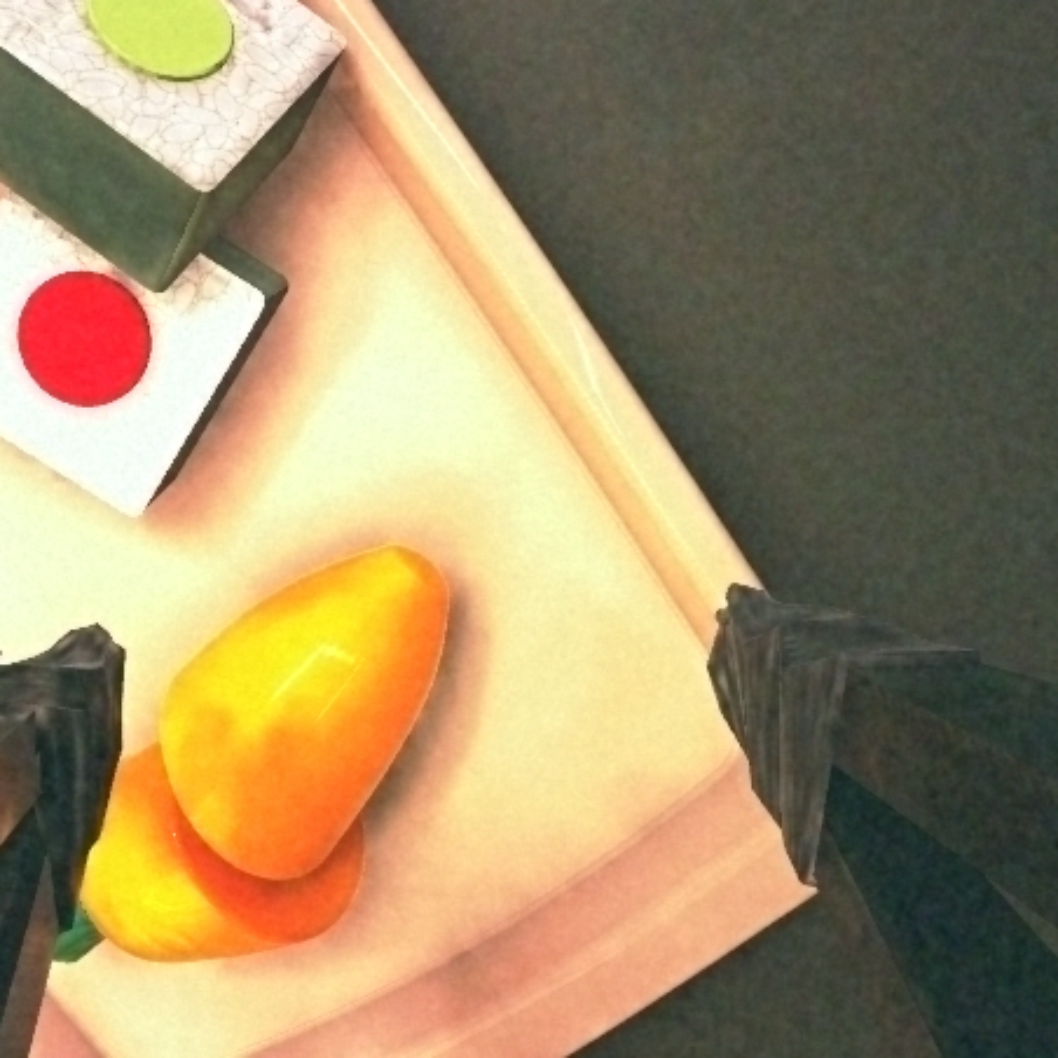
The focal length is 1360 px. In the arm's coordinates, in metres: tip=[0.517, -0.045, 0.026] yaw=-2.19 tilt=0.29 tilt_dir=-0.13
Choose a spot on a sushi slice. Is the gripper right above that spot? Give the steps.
Sushi slice: at (146, 43)
Where the gripper would land: (444, 501)
Error right in the image ≈ -0.032 m
Error up in the image ≈ 0.066 m
Image right, in the arm's axes = (cos(yaw), sin(yaw)) = (cos(-2.19), sin(-2.19)) = (-0.580, -0.814)
Image up, in the arm's axes = (-sin(yaw), cos(yaw)) = (0.814, -0.580)
Move = error right × image right + error up × image up = -0.032 × (-0.580, -0.814) + 0.066 × (0.814, -0.580) = (0.072, -0.012) m
Target = tip + move = (0.517, -0.045) + (0.072, -0.012) = (0.589, -0.057) m
Length of the move = √(0.072² + (-0.012)²) = 0.073 m
Lined up (within 0.02 m)? 0.073 ≥ 0.02, so no
